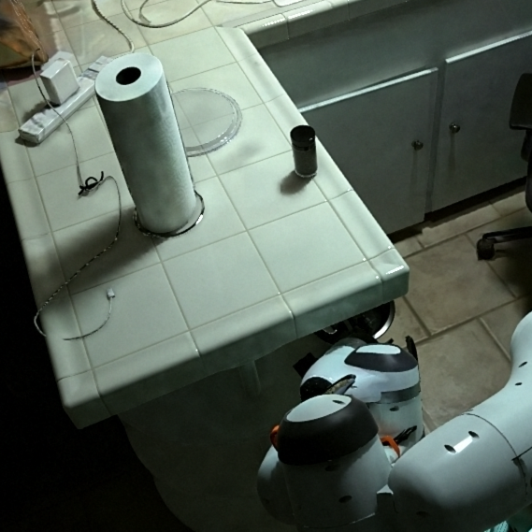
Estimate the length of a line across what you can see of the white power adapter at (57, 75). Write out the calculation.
Real size ≈ 7.2 cm
Opposite edges: (52, 63), (68, 98)
Size in pixels = √((68 - 52)² + (98 - 63)²) = 38 px
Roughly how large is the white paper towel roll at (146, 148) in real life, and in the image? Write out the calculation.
Real size ≈ 29.9 cm
Opposite edges: (122, 56), (169, 231)
Size in pixels = √((169 - 122)² + (231 - 56)²) = 181 px
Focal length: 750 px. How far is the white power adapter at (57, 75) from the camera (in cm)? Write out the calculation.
Depth = focal length × real size / size in pixels = 750 × 7.2 / 38 = 142.1 cm
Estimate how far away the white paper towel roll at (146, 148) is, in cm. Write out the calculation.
Depth = focal length × real size / size in pixels = 750 × 29.9 / 181 = 123.9 cm
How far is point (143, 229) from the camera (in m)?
1.296
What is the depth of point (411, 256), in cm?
242.6
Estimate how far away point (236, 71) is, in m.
1.569
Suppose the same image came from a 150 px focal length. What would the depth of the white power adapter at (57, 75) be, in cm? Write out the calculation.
Depth = focal length × real size / size in pixels = 150 × 7.2 / 38 = 28.4 cm
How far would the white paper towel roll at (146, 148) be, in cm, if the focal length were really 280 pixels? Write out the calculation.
Depth = focal length × real size / size in pixels = 280 × 29.9 / 181 = 46.3 cm
